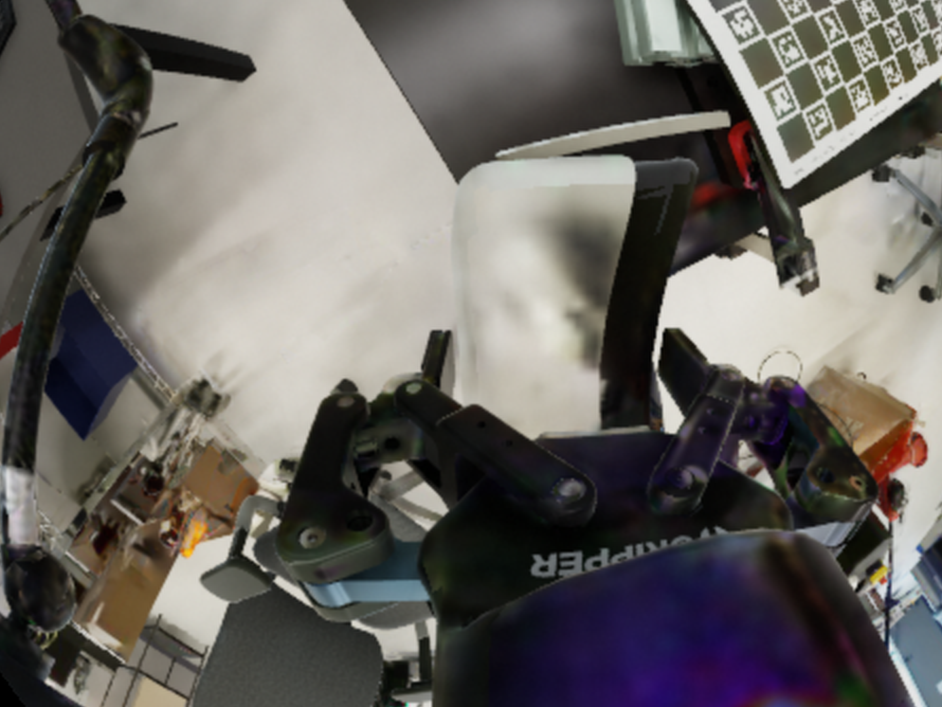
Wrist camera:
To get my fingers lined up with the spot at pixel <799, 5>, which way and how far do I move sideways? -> 123 mm to the right
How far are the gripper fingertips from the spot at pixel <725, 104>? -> Roughly 165 mm
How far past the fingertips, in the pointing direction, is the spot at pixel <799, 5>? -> Roughly 16 mm
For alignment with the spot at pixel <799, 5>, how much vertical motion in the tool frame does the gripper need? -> 168 mm up
